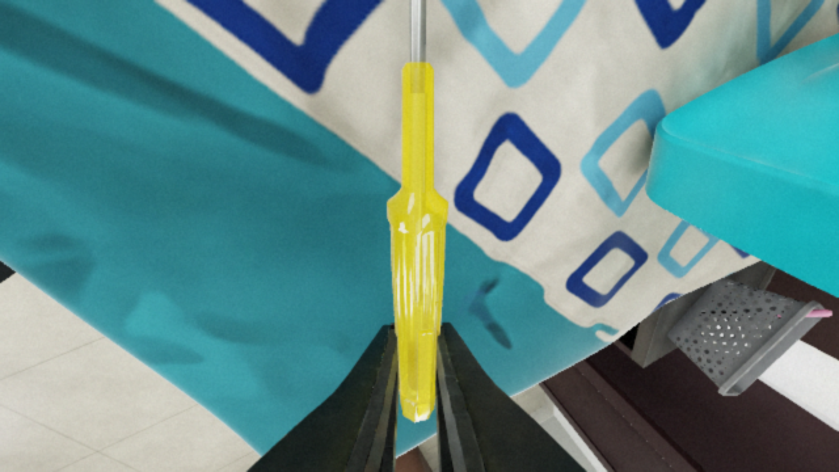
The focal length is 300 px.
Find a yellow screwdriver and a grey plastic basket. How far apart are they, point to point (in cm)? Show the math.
Yellow screwdriver: pixel (420, 219), depth ~ 6.2 cm
Grey plastic basket: pixel (767, 346), depth ~ 43.8 cm
Difference across the image ~ 54.0 cm
Depth difference = 43.8 - 6.2 = 37.6 cm
Total distance = sqrt(difference across the image**2 + depth difference**2) = sqrt(54.0**2 + 37.6**2) = 65.8 cm
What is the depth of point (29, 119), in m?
0.07
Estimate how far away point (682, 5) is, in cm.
9.6
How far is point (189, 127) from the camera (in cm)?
8.0
